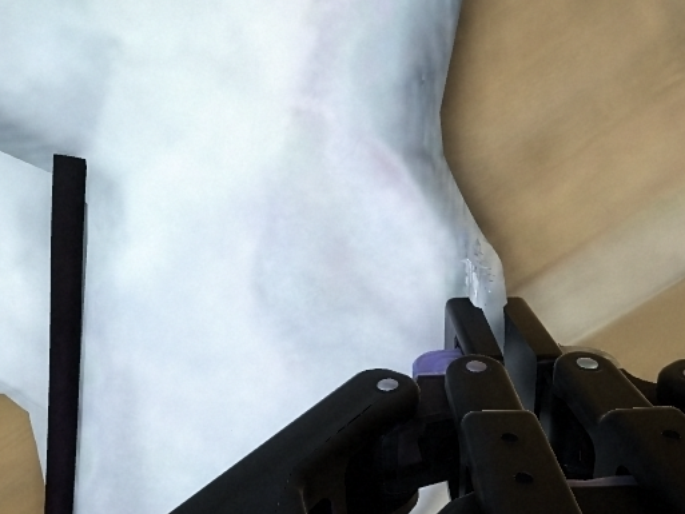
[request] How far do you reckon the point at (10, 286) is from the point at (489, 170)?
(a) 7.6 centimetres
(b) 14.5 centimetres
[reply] (b) 14.5 centimetres
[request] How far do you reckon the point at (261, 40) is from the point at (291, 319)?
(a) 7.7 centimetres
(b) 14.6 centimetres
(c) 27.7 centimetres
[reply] (a) 7.7 centimetres
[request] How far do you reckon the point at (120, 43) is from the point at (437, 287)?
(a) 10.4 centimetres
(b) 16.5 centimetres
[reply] (a) 10.4 centimetres
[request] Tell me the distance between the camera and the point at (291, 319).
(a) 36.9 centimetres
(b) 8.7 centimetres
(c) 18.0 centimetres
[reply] (c) 18.0 centimetres
